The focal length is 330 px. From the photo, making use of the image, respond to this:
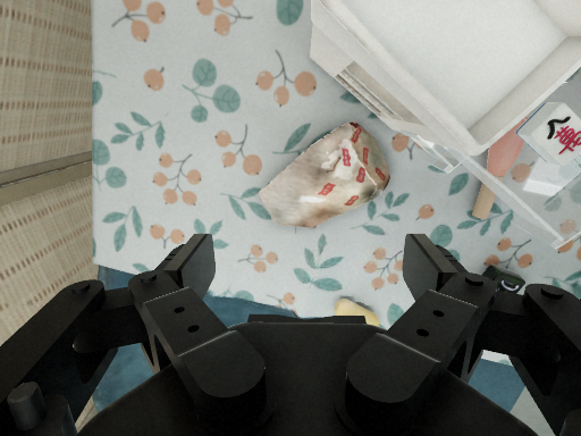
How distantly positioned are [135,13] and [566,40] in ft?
1.35

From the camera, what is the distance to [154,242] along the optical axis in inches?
18.71

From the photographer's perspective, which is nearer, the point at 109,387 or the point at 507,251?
the point at 507,251

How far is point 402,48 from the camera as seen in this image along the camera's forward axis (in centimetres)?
20.7

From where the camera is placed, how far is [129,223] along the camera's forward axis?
46.7 cm

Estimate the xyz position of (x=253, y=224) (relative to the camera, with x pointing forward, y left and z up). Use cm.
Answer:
(45.9, 5.2, -0.9)

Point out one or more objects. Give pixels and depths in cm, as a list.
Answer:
- mahjong tile (558, 126): 25.9 cm

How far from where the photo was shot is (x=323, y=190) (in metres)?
0.40

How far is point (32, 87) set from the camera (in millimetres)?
518

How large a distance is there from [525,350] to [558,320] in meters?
0.02

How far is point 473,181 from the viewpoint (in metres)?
0.43

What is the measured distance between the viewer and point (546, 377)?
8.8cm

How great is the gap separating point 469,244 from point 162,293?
0.46 meters

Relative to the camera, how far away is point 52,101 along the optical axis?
0.57 meters

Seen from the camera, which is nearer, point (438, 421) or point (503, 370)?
point (438, 421)

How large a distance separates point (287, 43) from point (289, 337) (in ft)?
1.25

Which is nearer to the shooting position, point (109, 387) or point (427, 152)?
point (427, 152)

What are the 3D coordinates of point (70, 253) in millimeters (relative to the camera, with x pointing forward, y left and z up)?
(637, 427, -70)
